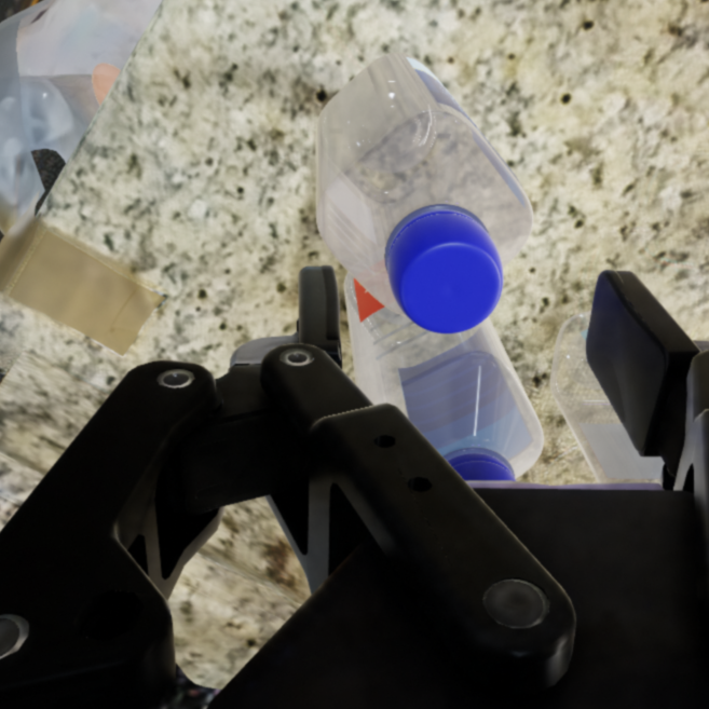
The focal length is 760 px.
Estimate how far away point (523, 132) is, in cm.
36.7
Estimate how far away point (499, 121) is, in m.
0.365
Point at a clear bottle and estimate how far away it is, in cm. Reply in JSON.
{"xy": [419, 135], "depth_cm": 23.1}
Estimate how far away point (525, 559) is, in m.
0.077
